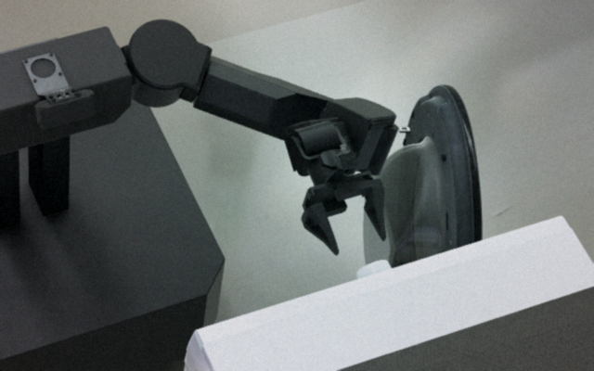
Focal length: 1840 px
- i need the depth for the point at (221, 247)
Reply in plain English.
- Around 12.2 feet.
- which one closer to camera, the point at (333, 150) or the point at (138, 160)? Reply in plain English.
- The point at (333, 150) is nearer the lens.
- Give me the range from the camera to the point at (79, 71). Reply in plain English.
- I'd estimate 9.7 feet.
